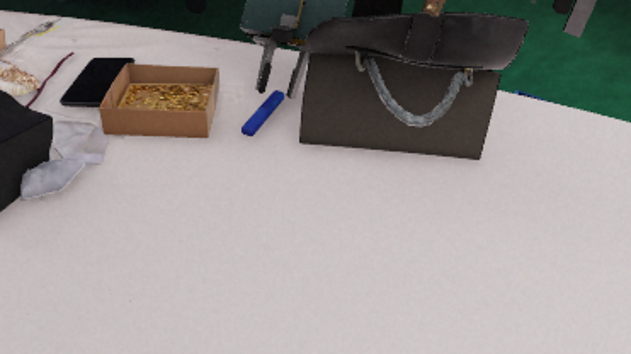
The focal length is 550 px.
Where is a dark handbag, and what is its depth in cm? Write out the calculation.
Pixel: (359, 79)
Edge pixels: (307, 58), (501, 76)
Span in the image = √((501 − 307)² + (76 − 58)²) = 195 px
Real span ≈ 23.7 cm
Distance from the camera = focal length × real span ÷ span in the image = 550 × 23.7 ÷ 195 = 66.8 cm
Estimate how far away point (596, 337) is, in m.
0.482
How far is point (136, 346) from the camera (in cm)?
45.5
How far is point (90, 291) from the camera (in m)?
0.499
